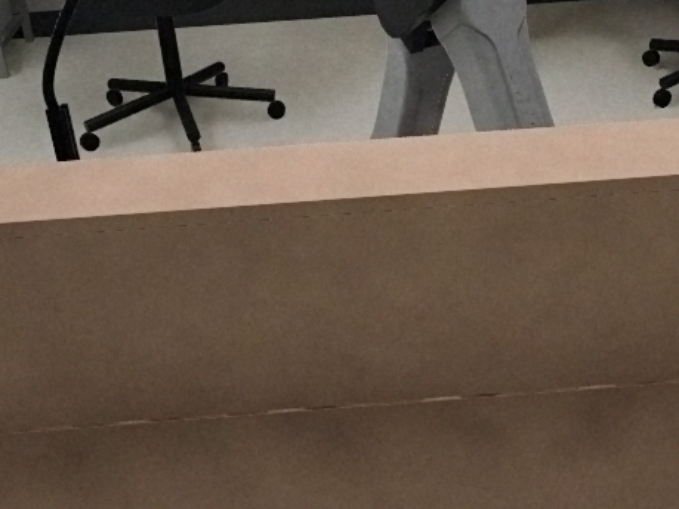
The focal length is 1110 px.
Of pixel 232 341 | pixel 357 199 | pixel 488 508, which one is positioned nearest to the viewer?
pixel 357 199

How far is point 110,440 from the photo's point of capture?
645 millimetres

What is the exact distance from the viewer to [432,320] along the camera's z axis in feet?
2.003

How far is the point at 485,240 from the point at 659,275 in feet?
0.327

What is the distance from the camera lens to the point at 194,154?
0.636 metres

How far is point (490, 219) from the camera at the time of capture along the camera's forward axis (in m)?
0.580

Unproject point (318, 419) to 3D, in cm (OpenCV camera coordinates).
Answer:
(-1.2, 9.5, 63.9)

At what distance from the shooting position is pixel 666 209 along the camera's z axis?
57.8cm

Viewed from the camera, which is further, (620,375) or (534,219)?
(620,375)

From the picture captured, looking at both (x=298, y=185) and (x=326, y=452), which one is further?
(x=326, y=452)

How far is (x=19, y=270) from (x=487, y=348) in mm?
256

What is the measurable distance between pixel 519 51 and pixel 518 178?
0.306m

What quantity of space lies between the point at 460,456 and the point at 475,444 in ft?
0.040

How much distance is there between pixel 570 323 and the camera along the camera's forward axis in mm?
612

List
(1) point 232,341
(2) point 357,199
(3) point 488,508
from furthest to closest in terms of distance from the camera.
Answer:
(3) point 488,508
(1) point 232,341
(2) point 357,199

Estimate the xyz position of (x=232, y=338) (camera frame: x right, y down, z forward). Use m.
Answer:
(-0.059, 0.046, 0.615)

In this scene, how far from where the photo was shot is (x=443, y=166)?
0.598 meters

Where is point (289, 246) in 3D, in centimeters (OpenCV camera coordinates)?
(-2.6, -0.4, 58.7)

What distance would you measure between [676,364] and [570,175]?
138 millimetres

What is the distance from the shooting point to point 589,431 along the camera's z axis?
64.7 centimetres

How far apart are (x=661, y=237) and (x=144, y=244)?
275mm

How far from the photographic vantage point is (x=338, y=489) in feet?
2.184

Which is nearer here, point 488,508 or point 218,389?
point 218,389
